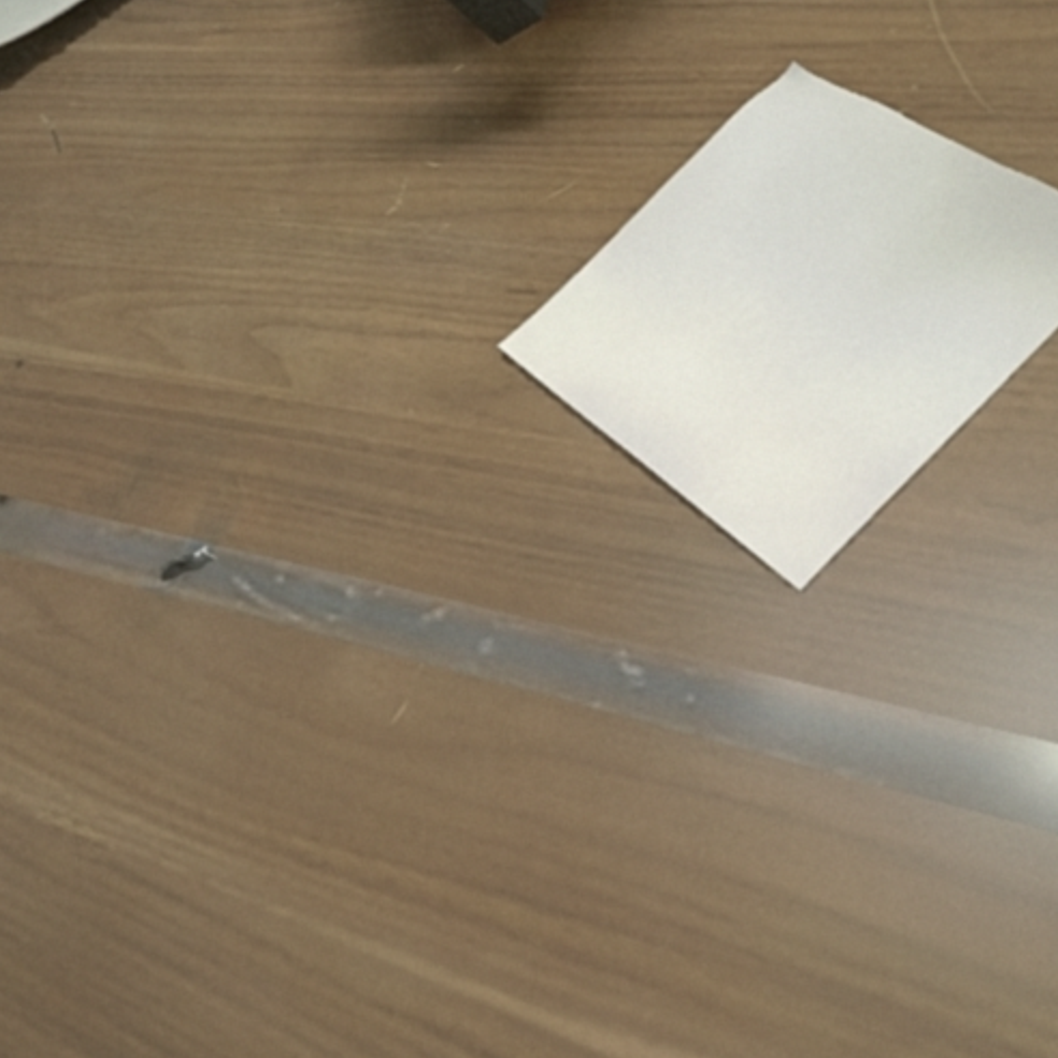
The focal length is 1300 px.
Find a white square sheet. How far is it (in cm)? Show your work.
Pixel: (807, 259)
Edge pixels: (649, 467), (965, 146)
Span in pixels = sqrt((965 - 649)^2 + (467 - 146)^2) = 450 px
Actual span ≈ 15.5 cm
Distance = focal length * actual span / span in pixels = 1300 * 15.5 / 450 = 44.8 cm
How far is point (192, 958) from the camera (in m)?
0.403
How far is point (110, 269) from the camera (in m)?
0.575
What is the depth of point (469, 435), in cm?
45.9
